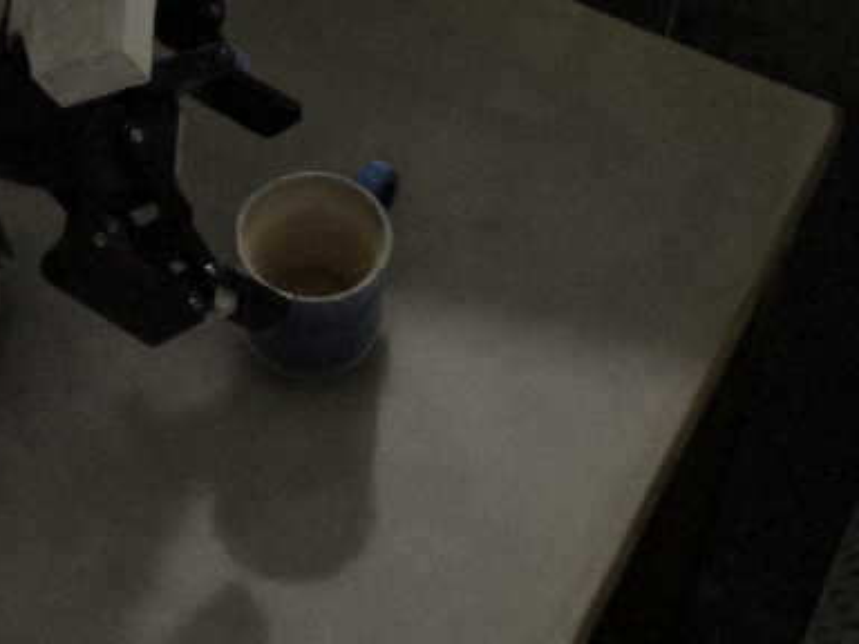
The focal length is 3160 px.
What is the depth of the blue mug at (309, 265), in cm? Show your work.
Actual span: about 8.5 cm
Endpoints: (295, 377), (321, 172)
Span in pixels = sqrt((321 - 295)^2 + (377 - 172)^2) = 207 px
Depth = focal length * actual span / span in pixels = 3160 * 8.5 / 207 = 129.8 cm
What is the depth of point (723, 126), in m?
1.360
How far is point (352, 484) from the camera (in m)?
1.264
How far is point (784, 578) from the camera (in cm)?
174.1
